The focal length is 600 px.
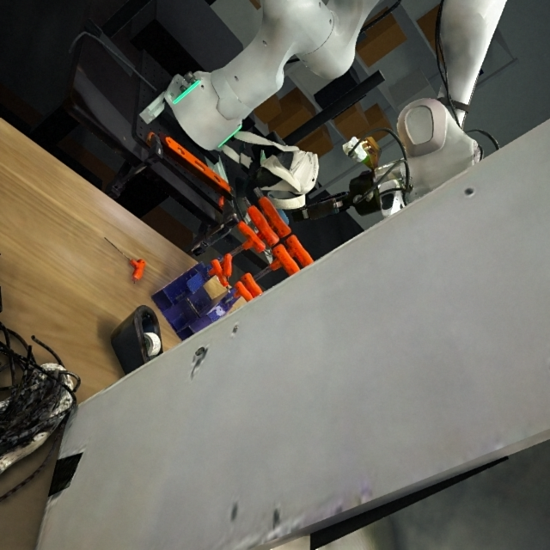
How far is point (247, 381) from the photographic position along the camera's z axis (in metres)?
0.632

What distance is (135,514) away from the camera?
24.47 inches

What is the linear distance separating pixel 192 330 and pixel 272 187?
458mm

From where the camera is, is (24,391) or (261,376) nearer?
(261,376)

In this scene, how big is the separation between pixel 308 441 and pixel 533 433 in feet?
0.637

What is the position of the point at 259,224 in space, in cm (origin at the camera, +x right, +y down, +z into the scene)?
(-3.0, -9.9, 119.0)

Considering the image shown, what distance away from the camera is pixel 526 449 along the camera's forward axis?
2.335ft

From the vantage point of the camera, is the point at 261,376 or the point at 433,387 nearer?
the point at 433,387

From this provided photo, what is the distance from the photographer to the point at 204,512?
0.560 meters

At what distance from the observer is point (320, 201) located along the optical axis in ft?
3.751

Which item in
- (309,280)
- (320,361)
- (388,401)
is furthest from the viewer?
(309,280)

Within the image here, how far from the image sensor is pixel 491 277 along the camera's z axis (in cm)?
50.7

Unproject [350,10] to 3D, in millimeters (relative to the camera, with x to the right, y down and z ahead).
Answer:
(152, -534, 1216)

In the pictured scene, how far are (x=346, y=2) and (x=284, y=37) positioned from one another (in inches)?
5.88

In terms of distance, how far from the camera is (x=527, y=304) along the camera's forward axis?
0.469m

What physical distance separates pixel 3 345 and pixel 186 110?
73.3 cm

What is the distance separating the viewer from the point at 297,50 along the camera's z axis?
1.225m
